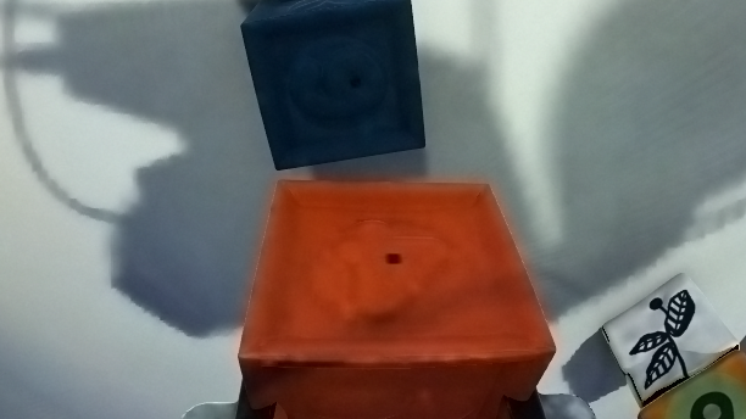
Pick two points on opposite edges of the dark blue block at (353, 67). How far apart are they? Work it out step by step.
Real size ~ 5.4 cm
Endpoints: (253, 83), (418, 58)
Size in the image = sqrt((418 - 253)**2 + (83 - 58)**2) = 167 px
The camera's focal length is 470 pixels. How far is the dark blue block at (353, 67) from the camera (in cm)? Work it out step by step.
Depth = focal length * real size / size in the image = 470 * 5.4 / 167 = 15.2 cm
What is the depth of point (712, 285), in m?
0.290
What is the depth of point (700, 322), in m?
0.240
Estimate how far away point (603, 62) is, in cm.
20.3
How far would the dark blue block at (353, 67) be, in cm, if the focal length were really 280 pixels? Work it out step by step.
Depth = focal length * real size / size in the image = 280 * 5.4 / 167 = 9.1 cm
